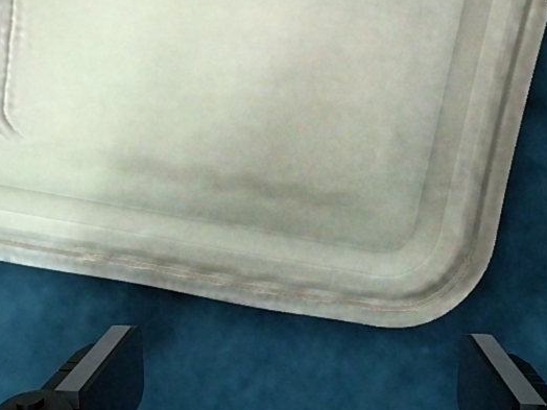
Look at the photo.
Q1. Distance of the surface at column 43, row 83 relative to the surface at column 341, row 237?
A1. Roughly 9.3 cm.

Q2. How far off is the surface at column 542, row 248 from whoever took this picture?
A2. Roughly 15.3 cm.

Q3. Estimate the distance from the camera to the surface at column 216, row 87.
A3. Roughly 14.9 cm.

